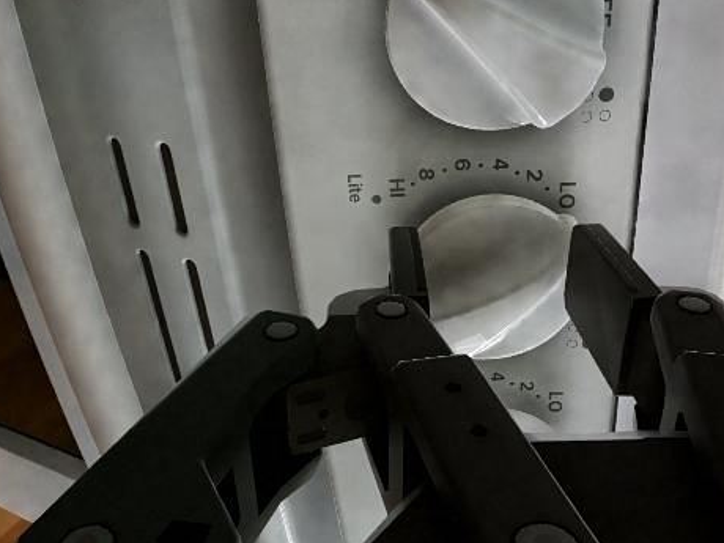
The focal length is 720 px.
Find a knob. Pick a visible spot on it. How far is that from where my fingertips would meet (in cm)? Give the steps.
Where the fingertips would meet: pixel (490, 262), depth: about 16.9 cm
Knob: pixel (465, 29), depth: about 15.5 cm
Ahead = object depth - fingertip depth = 15.5 - 16.9 = -1.4 cm
Right of the fingertips: about -0.9 cm
Down from the fingertips: about -5.0 cm
Total distance = sqrt(ahead^2 + right^2 + down^2) = sqrt((-1.4)^2 + (-0.9)^2 + (-5.0)^2) = 5.3 cm
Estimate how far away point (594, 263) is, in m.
0.15
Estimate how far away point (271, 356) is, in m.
0.11
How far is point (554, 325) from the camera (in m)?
0.20
